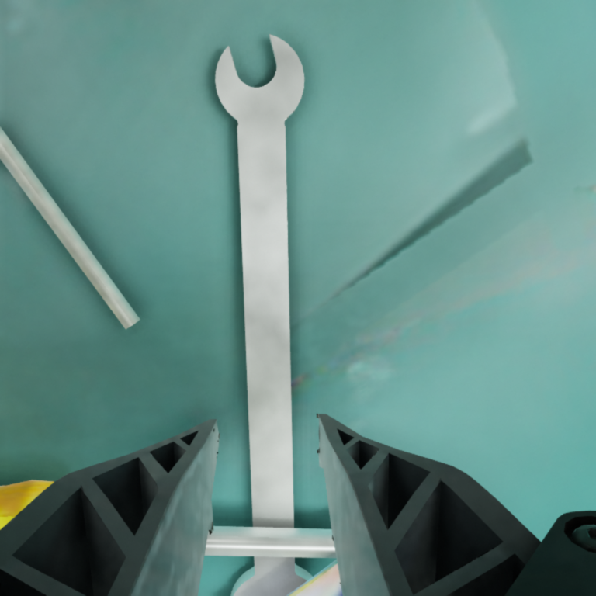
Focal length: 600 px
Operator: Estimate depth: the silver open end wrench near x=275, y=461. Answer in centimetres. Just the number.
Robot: 13.4
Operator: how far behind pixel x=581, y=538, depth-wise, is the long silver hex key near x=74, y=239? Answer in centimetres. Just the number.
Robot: 6.7
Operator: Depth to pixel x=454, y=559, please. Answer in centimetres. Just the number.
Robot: 7.6
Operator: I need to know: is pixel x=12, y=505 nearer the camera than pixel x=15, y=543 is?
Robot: nope
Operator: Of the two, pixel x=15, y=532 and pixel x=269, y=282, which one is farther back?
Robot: pixel x=269, y=282
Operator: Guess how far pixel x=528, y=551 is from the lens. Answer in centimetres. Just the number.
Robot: 6.2
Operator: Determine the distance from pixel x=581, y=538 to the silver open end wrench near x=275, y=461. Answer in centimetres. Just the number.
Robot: 8.6
